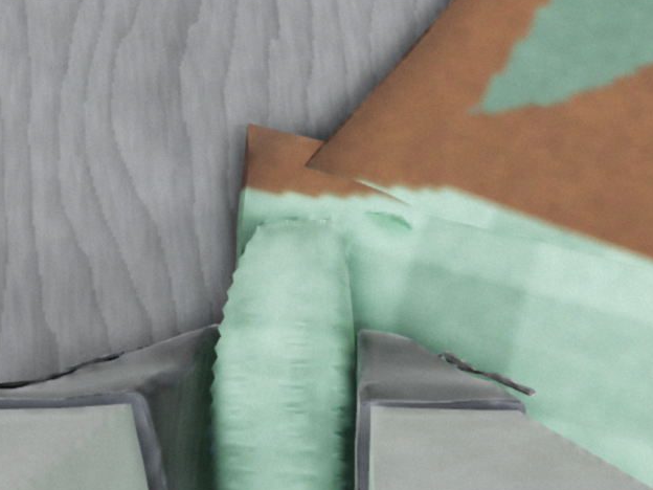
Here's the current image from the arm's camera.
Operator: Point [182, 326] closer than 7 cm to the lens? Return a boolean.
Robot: false
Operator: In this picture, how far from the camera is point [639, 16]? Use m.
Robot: 0.098 m
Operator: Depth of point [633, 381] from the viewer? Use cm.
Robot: 8.7 cm
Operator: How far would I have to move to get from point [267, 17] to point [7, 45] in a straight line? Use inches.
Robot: 1.4 in
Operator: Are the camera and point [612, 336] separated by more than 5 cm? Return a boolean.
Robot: true
